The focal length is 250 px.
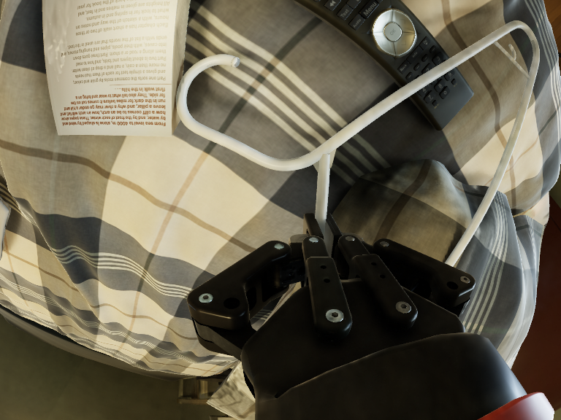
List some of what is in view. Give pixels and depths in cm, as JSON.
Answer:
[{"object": "white clothes hanger", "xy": [321, 160], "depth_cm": 14.6}]

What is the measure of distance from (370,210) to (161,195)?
0.653ft

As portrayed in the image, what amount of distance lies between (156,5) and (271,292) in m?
0.172

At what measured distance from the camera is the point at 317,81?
16.6 cm

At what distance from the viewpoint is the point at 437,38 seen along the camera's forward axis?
5.47 inches

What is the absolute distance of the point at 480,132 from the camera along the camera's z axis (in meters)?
0.194

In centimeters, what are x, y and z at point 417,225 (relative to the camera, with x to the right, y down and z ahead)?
(10.7, 1.2, 17.3)

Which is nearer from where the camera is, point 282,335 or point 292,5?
point 282,335

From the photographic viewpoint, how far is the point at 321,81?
0.544 ft

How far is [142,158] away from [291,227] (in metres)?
0.168

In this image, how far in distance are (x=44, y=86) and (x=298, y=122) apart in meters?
0.222

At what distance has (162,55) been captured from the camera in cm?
11.6

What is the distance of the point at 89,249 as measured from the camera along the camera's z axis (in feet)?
0.849

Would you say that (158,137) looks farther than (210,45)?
Yes

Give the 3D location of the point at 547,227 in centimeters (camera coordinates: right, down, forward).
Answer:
(91.7, 6.1, 48.8)

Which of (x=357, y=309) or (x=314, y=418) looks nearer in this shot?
(x=314, y=418)

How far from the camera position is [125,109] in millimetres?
134

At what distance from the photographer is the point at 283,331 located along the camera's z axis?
73 millimetres
